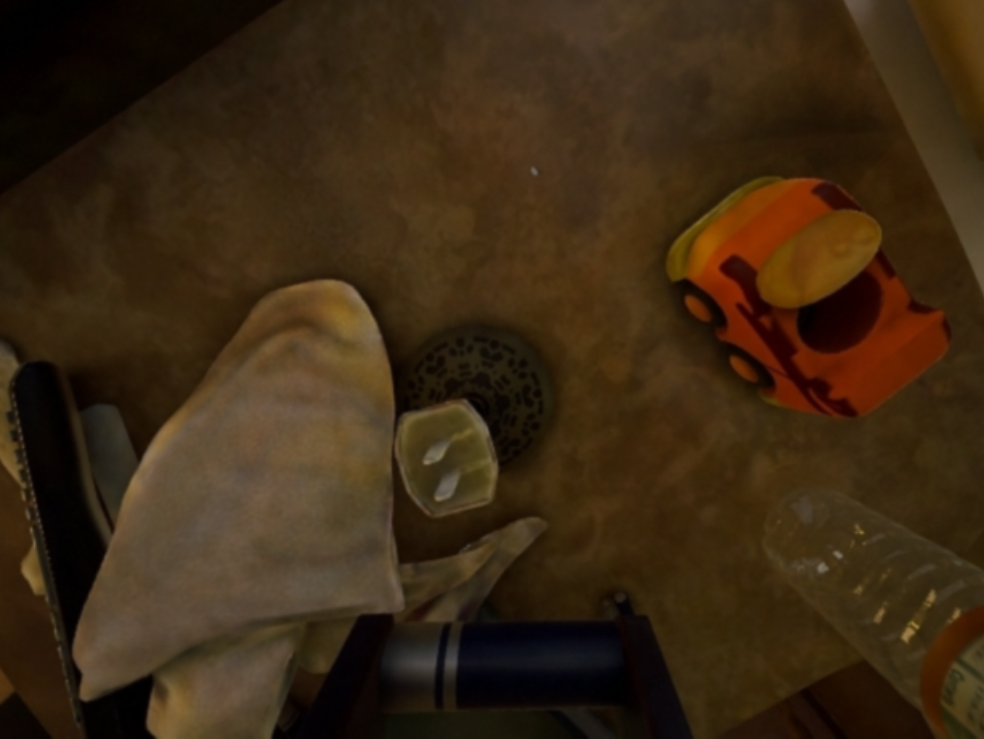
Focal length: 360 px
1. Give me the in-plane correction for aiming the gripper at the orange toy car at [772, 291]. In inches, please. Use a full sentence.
Relative to where the gripper currently aims, the orange toy car at [772, 291] lies 4.4 inches to the right and 3.0 inches up.
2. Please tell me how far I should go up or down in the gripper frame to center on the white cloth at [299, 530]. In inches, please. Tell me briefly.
Move the gripper 1.4 inches down.
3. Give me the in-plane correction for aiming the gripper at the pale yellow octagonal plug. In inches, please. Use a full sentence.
Relative to where the gripper currently aims, the pale yellow octagonal plug lies 0.8 inches to the left and 0.5 inches up.
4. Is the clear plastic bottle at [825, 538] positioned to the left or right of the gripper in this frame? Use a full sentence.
Compared with the jaws, the clear plastic bottle is off to the right.
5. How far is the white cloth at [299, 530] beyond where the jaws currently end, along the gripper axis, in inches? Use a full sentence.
The axial distance from the jaws to the white cloth at [299, 530] is 3.3 inches.
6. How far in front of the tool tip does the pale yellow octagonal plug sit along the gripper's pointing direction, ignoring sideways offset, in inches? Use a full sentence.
Ignoring sideways offset, the pale yellow octagonal plug is ahead of the fingertips along the tool axis by 1.9 inches.
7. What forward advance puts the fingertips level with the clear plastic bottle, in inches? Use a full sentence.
Depth-wise, along the approach, the clear plastic bottle lies in front of the fingers by 3.8 inches.
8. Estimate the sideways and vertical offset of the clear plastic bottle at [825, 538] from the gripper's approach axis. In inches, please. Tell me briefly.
Shift 6.3 inches to the right and 2.0 inches down.
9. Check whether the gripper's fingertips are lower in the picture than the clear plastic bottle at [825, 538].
Yes.
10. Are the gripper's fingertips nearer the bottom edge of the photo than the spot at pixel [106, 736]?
No.
